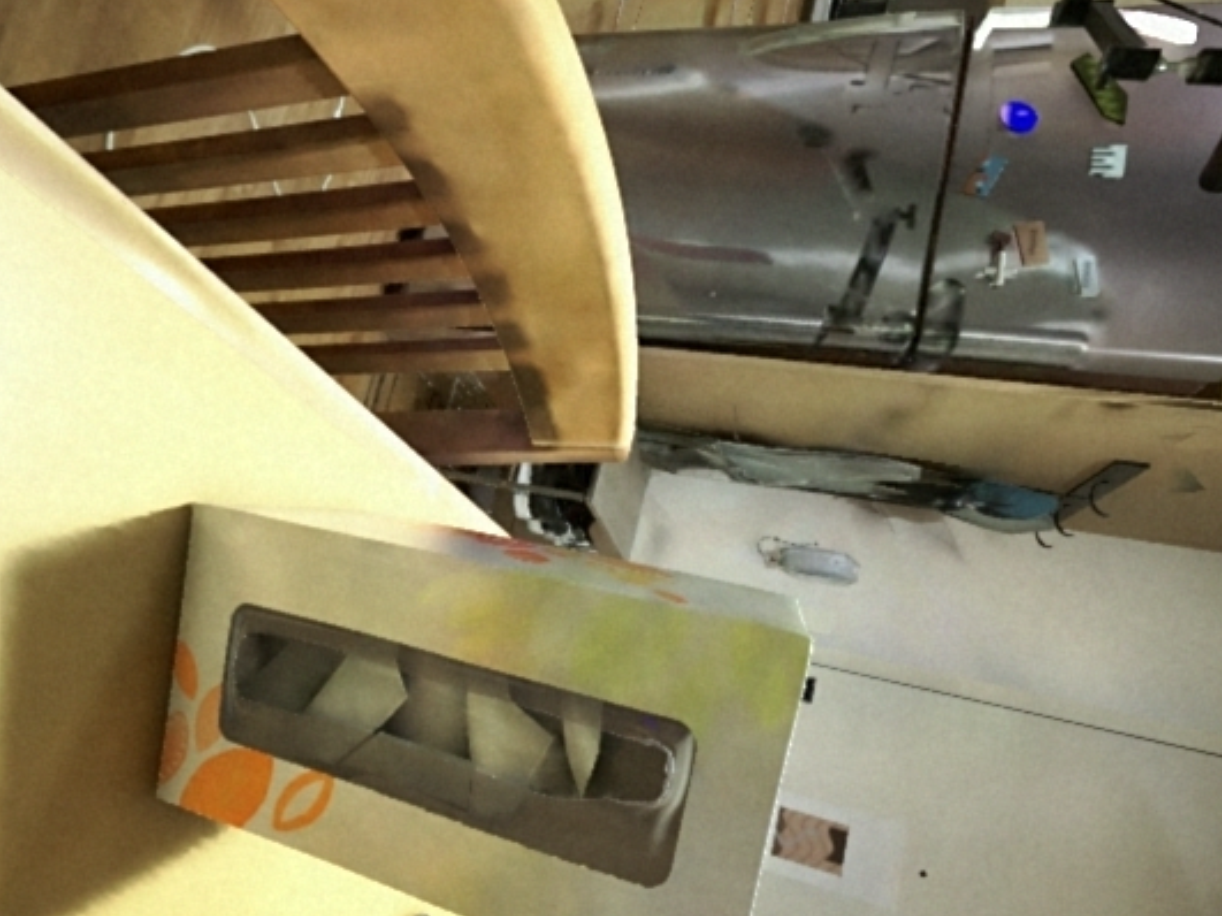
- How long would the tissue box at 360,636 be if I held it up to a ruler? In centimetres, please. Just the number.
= 22.2
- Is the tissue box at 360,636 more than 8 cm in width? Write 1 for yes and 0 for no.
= 1
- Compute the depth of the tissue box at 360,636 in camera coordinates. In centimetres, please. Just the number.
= 25.3
